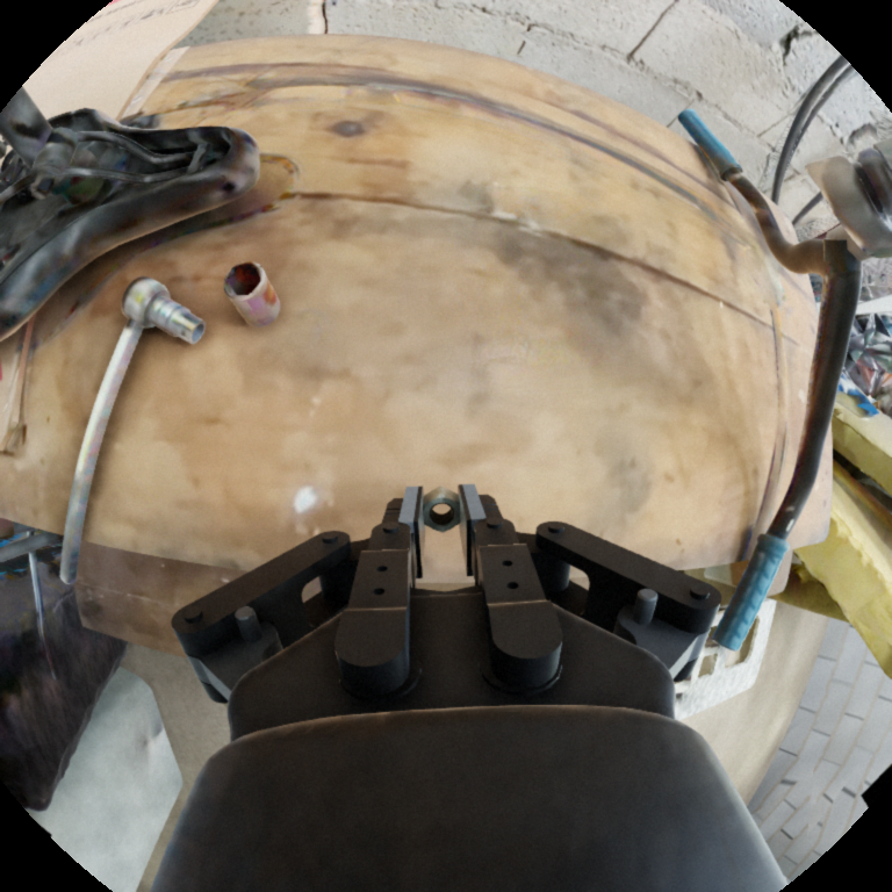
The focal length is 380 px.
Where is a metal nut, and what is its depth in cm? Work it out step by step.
Position in the image: (441, 526)
Edges: (440, 486), (442, 532)
Size in pixels = sqrt((442 - 440)**2 + (532 - 486)**2) = 46 px
Physical size ~ 1.9 cm
Depth = focal length * physical size / size in pixels = 380 * 1.9 / 46 = 15.7 cm
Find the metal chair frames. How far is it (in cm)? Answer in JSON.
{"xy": [51, 538], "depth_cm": 39.6}
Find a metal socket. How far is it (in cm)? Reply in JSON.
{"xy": [243, 289], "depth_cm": 16.7}
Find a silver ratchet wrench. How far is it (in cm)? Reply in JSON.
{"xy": [149, 308], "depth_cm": 15.2}
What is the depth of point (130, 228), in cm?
13.9
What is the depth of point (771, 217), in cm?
23.6
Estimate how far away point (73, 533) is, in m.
0.144
